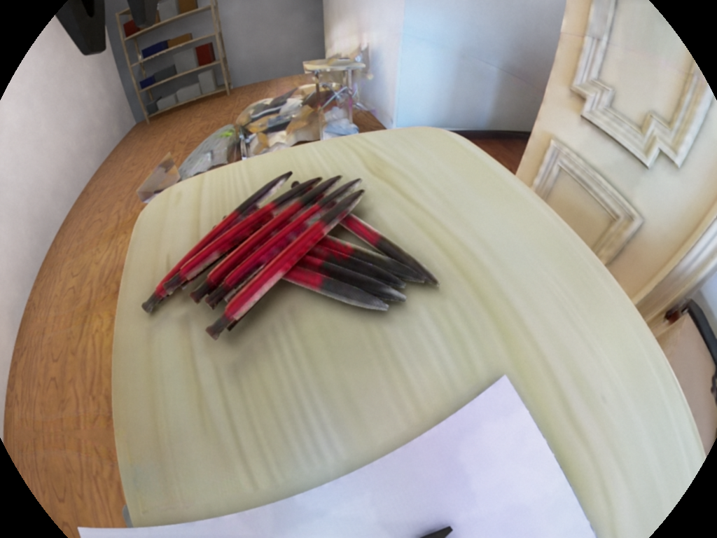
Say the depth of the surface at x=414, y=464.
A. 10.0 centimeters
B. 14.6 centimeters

A

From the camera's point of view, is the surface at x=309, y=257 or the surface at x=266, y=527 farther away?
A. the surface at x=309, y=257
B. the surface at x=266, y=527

A

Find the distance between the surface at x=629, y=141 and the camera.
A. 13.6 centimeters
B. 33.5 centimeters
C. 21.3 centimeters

B

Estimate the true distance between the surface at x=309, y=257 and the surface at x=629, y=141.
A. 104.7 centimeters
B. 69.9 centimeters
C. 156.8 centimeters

B

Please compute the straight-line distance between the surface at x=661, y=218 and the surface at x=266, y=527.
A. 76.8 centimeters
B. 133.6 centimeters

A

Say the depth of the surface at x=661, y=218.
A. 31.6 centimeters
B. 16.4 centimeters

A

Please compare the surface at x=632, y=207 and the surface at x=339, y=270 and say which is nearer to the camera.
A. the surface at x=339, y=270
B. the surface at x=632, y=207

A

